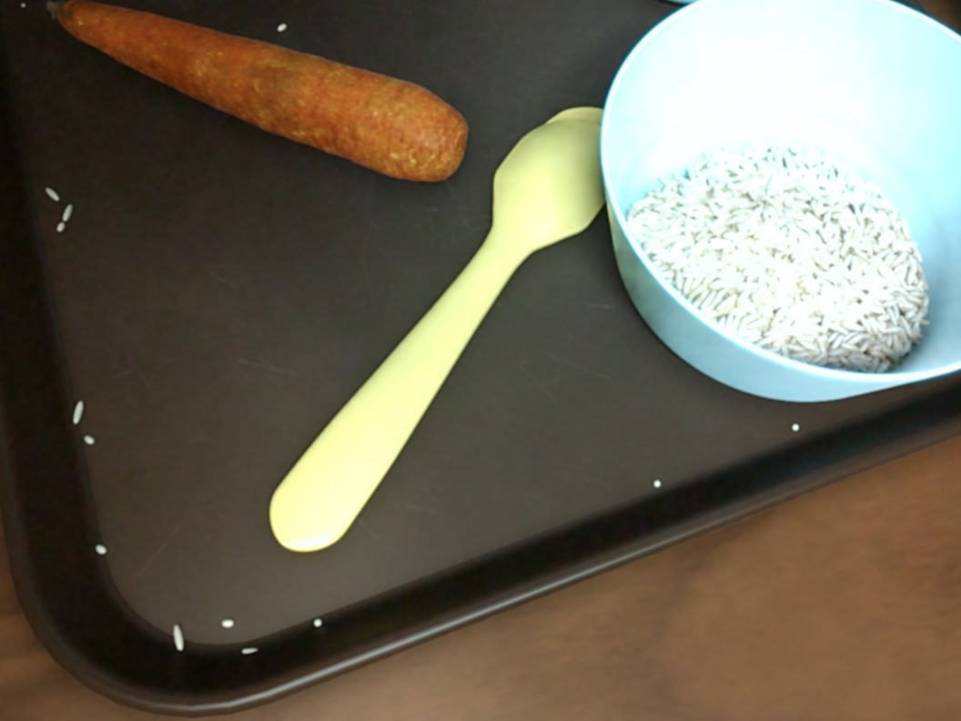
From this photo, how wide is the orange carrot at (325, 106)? 2 cm.
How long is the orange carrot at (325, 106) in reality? 13 cm.
